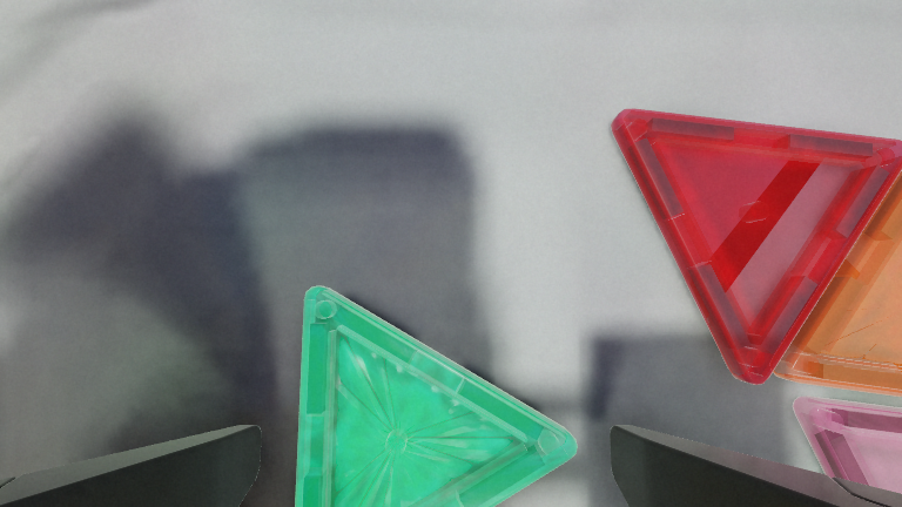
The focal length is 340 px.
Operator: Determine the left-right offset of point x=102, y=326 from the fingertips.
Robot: Estimate: 8.3 cm to the left.
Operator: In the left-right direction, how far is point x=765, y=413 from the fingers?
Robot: 7.9 cm to the right, approximately.
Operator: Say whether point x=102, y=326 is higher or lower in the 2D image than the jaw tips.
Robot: Point x=102, y=326 is higher in the 2D image.
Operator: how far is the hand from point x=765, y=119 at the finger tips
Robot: 11.8 cm in a straight line.
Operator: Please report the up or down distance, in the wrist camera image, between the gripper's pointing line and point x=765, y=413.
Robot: Go 0.5 cm up.
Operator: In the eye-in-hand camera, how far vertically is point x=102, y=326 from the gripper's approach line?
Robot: It's 2.6 cm up.
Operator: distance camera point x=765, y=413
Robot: Around 8.3 cm.
